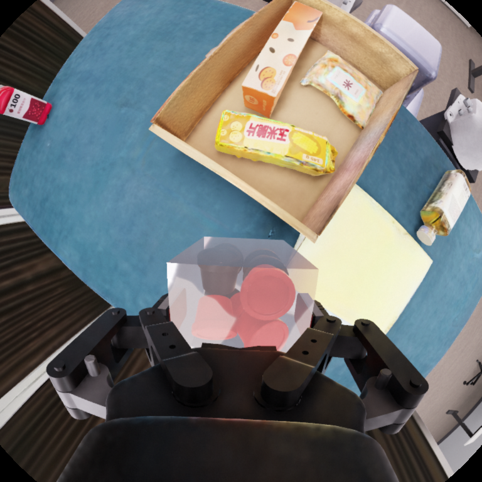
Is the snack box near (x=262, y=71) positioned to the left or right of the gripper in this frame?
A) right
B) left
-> A
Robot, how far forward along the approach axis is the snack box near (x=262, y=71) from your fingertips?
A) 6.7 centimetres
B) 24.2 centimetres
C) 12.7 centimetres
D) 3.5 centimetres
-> C
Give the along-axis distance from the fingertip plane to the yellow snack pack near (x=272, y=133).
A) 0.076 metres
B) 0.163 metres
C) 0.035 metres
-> B
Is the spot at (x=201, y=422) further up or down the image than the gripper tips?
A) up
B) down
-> B
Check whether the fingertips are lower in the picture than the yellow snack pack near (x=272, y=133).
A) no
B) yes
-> B
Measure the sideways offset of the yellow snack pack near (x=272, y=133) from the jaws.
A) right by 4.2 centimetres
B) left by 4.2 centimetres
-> A
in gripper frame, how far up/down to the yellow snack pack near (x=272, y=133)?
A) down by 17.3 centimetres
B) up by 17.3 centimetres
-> B
